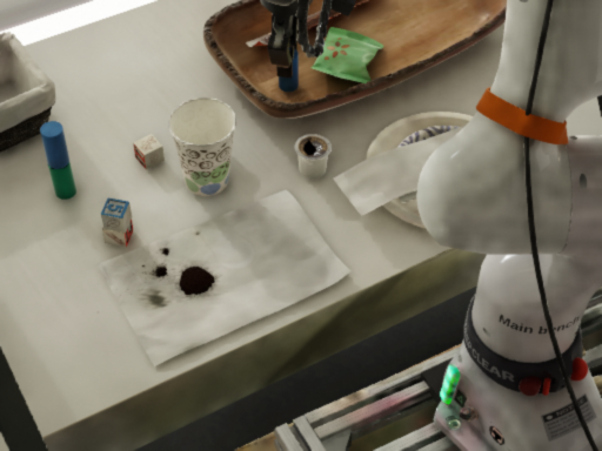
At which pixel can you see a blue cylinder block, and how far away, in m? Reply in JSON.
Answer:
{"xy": [57, 156], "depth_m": 1.496}

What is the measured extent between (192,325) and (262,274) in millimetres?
119

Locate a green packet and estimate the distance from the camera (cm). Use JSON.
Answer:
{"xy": [342, 49], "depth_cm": 170.1}

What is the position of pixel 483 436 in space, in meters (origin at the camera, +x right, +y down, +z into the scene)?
(0.201, 0.231, 1.264)

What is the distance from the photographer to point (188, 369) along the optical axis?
4.551ft

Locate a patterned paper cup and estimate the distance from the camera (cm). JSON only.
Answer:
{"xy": [212, 146], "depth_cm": 147.8}

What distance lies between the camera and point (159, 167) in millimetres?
1600

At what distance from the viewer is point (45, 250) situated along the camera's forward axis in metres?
1.503

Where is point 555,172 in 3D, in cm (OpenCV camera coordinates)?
(22.3, -4.7, 100.9)

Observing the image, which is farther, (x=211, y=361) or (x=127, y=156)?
(x=127, y=156)

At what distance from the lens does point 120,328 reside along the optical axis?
4.675 ft

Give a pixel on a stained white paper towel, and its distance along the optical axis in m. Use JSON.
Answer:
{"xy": [187, 302], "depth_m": 1.449}

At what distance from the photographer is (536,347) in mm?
1153

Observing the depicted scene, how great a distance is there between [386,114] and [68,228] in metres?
0.484

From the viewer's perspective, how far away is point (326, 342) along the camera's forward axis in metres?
1.511

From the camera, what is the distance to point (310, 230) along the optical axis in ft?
4.980

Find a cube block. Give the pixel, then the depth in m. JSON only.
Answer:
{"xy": [113, 215], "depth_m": 1.464}

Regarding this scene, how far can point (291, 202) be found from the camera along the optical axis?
1.547 metres

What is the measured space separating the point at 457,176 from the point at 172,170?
662 mm

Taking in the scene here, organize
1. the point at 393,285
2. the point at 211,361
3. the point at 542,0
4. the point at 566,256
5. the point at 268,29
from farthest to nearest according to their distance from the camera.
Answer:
the point at 268,29, the point at 393,285, the point at 211,361, the point at 566,256, the point at 542,0

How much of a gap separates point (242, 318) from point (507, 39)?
1.847ft

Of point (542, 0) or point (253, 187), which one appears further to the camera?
point (253, 187)
